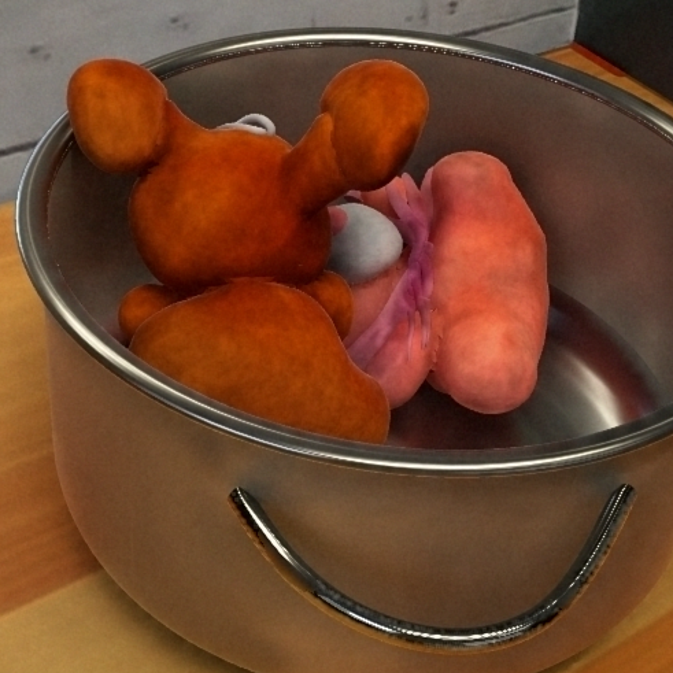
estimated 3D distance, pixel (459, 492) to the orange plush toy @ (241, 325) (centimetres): 6.0
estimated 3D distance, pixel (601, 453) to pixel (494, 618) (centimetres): 3.5
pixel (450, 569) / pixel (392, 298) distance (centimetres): 8.5
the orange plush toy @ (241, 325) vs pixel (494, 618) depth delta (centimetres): 2.8
